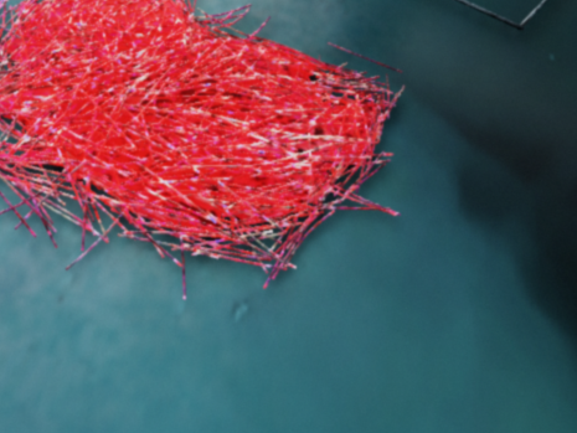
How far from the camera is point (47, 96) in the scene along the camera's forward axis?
0.16 metres

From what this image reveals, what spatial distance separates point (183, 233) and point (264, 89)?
38mm

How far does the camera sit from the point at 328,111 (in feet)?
0.56

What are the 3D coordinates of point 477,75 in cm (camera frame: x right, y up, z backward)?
(3.9, 2.9, -19.1)

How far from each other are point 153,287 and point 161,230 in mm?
11

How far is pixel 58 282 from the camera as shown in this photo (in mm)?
134

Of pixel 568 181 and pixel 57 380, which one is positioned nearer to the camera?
pixel 57 380

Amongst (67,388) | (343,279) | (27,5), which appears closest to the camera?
(67,388)

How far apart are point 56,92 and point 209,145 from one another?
2.8cm

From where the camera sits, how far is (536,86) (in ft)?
0.63

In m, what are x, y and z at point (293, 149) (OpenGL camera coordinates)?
(0.001, 0.011, -0.159)

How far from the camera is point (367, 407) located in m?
0.13

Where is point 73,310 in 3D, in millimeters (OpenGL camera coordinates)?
(-31, -13, -132)

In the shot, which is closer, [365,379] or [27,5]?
[365,379]

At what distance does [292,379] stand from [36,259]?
41 mm

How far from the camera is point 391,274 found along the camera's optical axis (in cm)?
15.0

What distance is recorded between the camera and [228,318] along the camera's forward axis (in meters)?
0.14

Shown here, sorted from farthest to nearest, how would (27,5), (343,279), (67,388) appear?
1. (27,5)
2. (343,279)
3. (67,388)

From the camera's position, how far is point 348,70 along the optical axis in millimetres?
181

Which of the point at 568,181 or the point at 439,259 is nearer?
the point at 439,259

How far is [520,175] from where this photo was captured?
17.3 cm

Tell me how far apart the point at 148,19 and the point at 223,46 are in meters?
0.02
